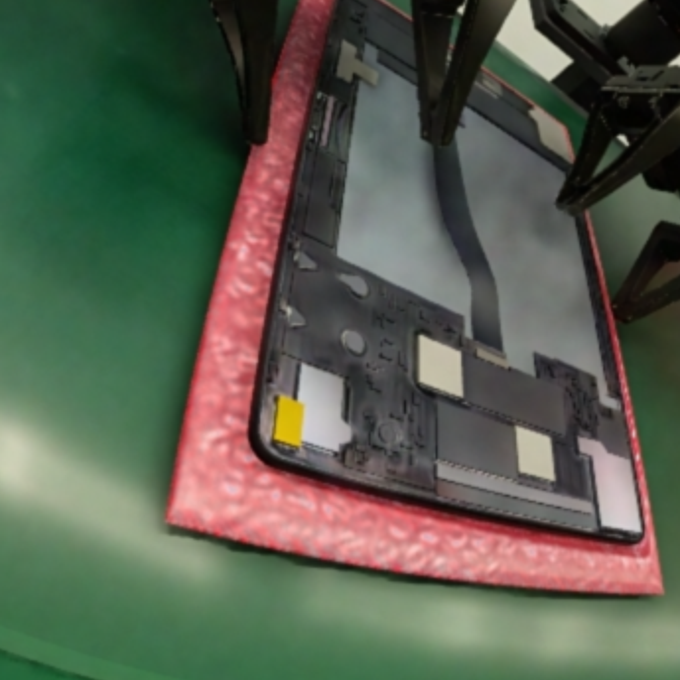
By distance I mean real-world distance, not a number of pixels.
The distance of pixel (456, 434) from pixel (328, 436) is about 1.8 inches.
The distance of pixel (121, 42) from pixel (343, 274) is about 4.6 inches.
The distance of pixel (286, 196) from pixel (349, 610) is about 5.1 inches.
